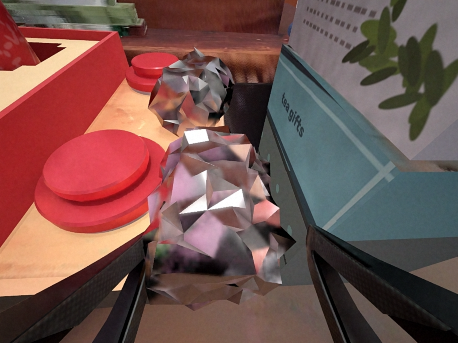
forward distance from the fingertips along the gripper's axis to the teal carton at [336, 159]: 11.0 centimeters
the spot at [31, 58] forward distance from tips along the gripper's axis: 20.4 centimeters
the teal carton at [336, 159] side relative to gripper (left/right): right
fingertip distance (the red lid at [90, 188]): 9.3 centimeters
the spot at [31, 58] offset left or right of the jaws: 24.7 centimeters to the left
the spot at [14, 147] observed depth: 13.0 centimeters
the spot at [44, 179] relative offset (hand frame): 11.9 centimeters to the left, then 1.8 centimeters up, then 3.6 centimeters forward
